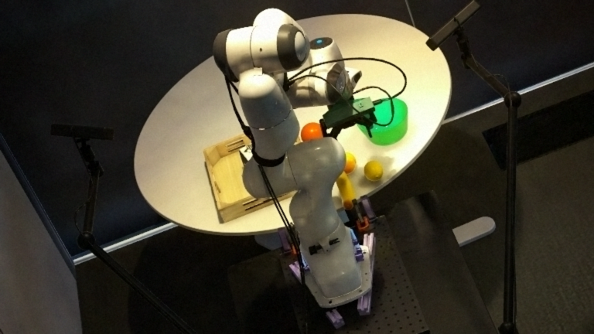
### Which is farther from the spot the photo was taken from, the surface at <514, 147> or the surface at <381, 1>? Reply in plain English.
The surface at <381, 1> is farther.

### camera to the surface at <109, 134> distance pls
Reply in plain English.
The depth is 11.6 ft.

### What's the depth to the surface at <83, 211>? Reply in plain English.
Maybe 17.5 ft.

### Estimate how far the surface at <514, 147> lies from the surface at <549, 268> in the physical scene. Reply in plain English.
Somewhere around 4.2 ft.

